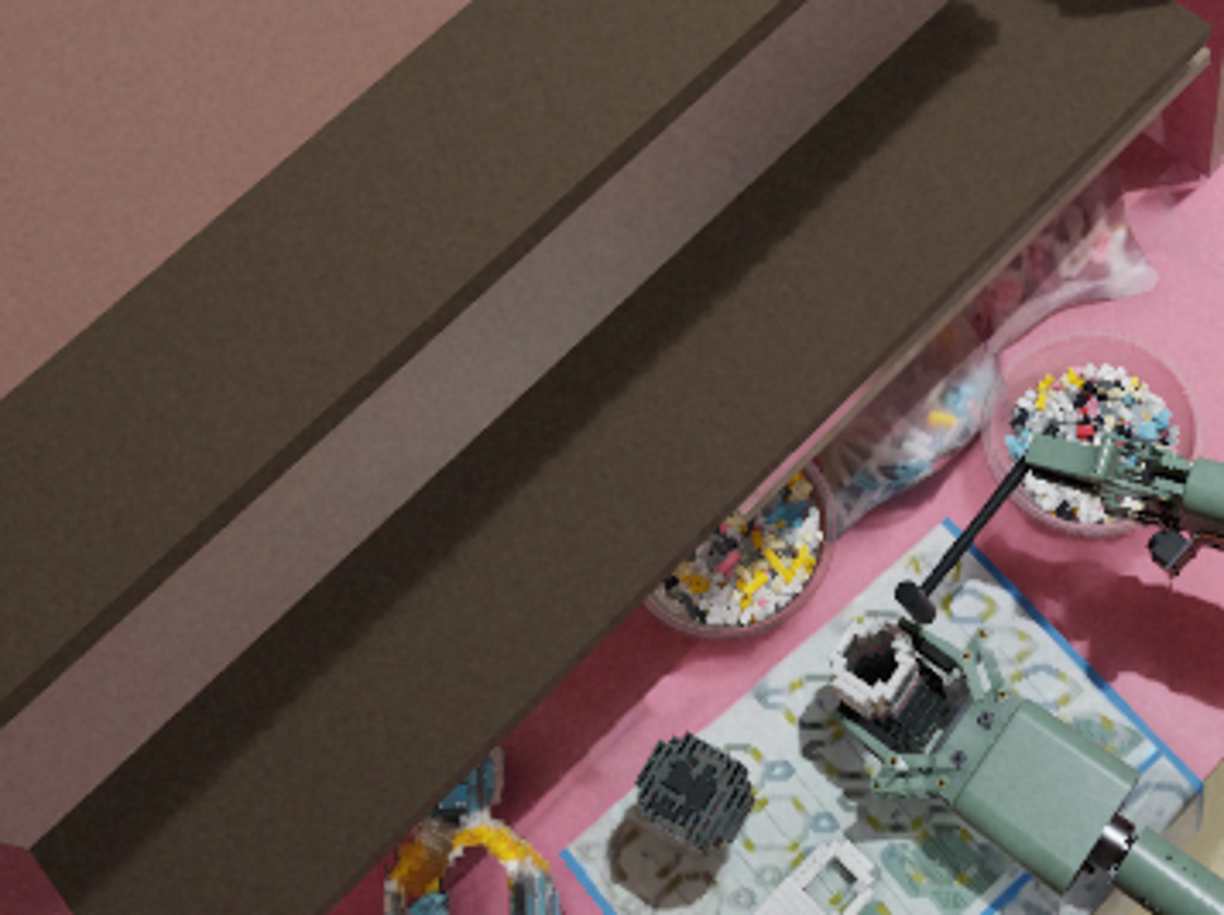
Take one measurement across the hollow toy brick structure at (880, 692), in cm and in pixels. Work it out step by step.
True span ≈ 6.0 cm
Edge pixels: (860, 716), (915, 654)
Apparent span = sqrt((915 - 860)^2 + (716 - 654)^2) = 83 px
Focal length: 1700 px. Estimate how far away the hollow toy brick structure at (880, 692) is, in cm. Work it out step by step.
Depth = focal length * true span / apparent span = 1700 * 6.0 / 83 = 122.9 cm
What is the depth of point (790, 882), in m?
1.220
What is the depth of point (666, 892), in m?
1.247
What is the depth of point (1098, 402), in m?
1.345
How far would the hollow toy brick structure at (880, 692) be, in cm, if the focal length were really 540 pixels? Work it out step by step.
Depth = focal length * true span / apparent span = 540 * 6.0 / 83 = 39.0 cm
